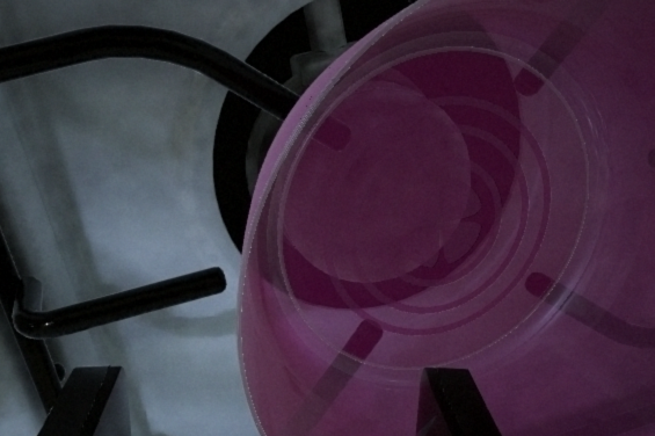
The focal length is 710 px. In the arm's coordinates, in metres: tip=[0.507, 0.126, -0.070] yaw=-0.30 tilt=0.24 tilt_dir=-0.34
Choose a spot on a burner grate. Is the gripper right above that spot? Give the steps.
Burner grate: at (81, 43)
Where the gripper would land: (245, 346)
Error right in the picture ≈ -0.025 m
Error up in the picture ≈ 0.053 m
Picture right, in the arm's axes = (cos(yaw), sin(yaw)) = (cos(-0.30), sin(-0.30)) = (0.955, -0.296)
Picture up, in the arm's axes = (-sin(yaw), cos(yaw)) = (0.296, 0.955)
Move = error right × picture right + error up × picture up = -0.025 × (0.955, -0.296) + 0.053 × (0.296, 0.955) = (-0.008, 0.058) m
New position = tip + move = (0.507, 0.126) + (-0.008, 0.058) = (0.499, 0.184) m
Length of the move = √((-0.008)² + 0.058²) = 0.059 m
Lined up (within 0.02 m)? 0.059 ≥ 0.02, so no
